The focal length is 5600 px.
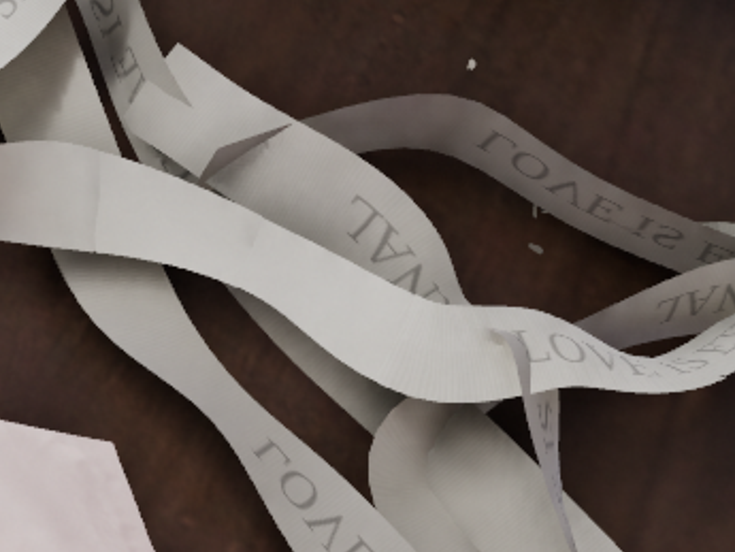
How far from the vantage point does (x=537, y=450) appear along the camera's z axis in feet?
3.878

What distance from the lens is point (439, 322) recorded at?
1.185m

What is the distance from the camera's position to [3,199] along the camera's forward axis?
1.156 meters

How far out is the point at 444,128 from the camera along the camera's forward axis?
124.6 centimetres

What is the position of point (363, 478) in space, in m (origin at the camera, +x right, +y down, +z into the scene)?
(-0.001, 0.043, 1.190)

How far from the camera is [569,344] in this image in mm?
1198

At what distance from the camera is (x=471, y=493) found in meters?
1.196

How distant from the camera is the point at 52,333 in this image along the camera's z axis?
1172 millimetres

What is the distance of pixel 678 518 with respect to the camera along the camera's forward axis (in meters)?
1.226

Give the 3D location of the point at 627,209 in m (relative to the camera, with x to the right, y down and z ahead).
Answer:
(0.058, -0.015, 1.249)

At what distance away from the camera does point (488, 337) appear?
118.8 cm
